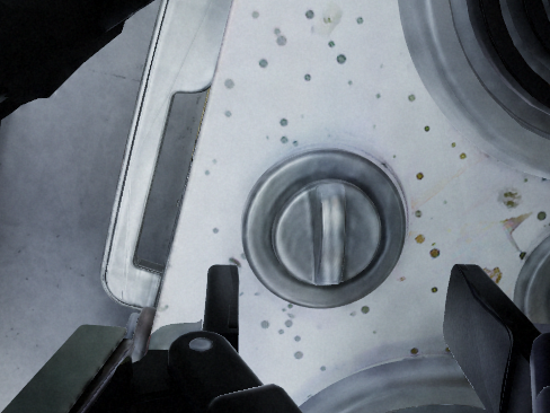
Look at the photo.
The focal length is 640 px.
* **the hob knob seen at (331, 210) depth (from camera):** 0.191 metres
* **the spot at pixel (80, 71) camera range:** 0.735 metres
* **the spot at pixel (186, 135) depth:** 0.764 metres
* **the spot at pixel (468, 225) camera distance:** 0.218 metres
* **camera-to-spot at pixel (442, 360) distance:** 0.225 metres
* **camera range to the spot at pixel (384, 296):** 0.220 metres
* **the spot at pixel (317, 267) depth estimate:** 0.197 metres
